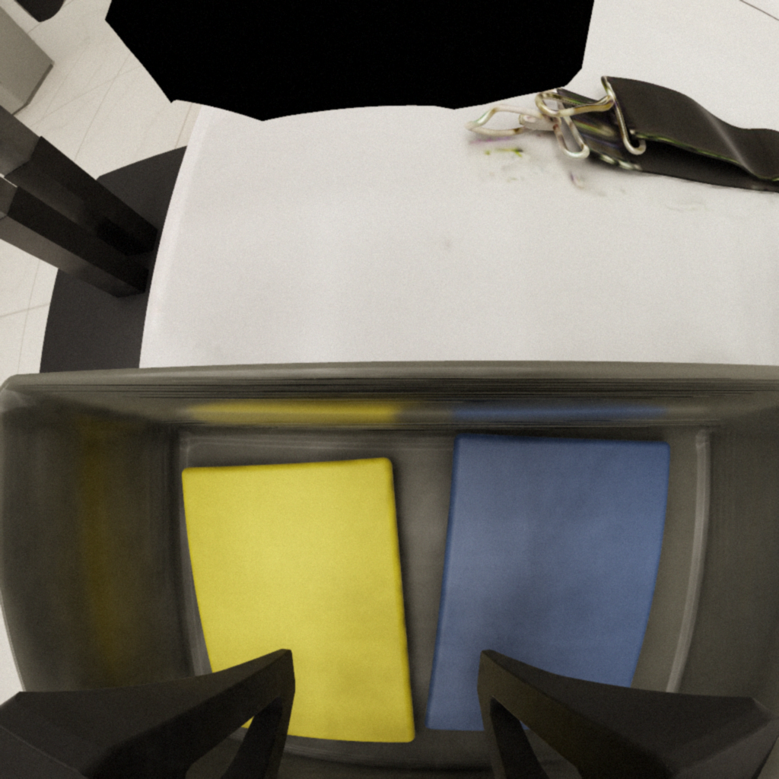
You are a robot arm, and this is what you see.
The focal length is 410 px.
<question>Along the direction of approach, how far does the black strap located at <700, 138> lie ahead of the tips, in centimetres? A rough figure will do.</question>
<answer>1cm from the fingertips.</answer>
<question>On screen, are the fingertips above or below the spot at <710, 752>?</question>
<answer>In the photo, the fingertips are above the spot at <710, 752>.</answer>
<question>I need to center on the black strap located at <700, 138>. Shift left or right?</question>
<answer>My answer: right.</answer>
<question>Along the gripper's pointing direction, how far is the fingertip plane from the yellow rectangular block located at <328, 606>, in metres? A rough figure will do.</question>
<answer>Approximately 0.02m.</answer>
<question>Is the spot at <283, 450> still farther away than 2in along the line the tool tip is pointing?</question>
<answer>no</answer>
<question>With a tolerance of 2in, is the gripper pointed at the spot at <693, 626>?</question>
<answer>no</answer>
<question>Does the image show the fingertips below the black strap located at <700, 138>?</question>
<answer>Yes.</answer>
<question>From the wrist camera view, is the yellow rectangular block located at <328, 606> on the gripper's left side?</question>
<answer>yes</answer>
